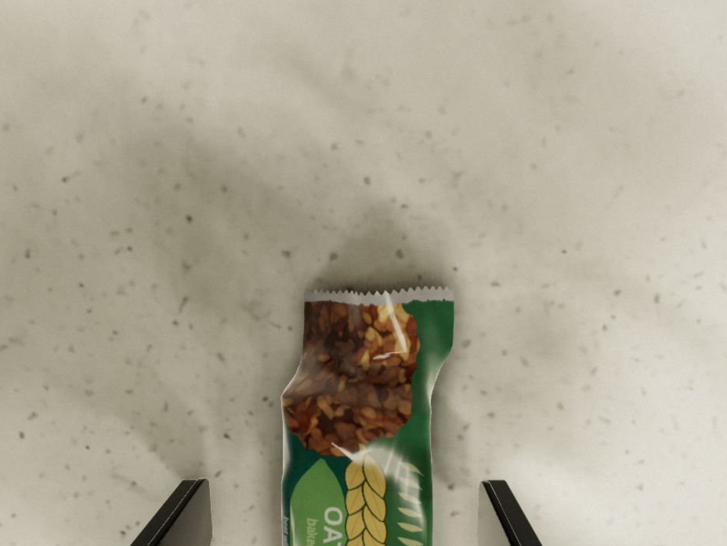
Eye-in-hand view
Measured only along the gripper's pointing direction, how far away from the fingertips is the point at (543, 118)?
0.6 cm.
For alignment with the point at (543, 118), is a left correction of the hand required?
No.
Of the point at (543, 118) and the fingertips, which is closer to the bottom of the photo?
The fingertips.
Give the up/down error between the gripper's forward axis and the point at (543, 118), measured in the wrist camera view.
Up 11.4 cm.
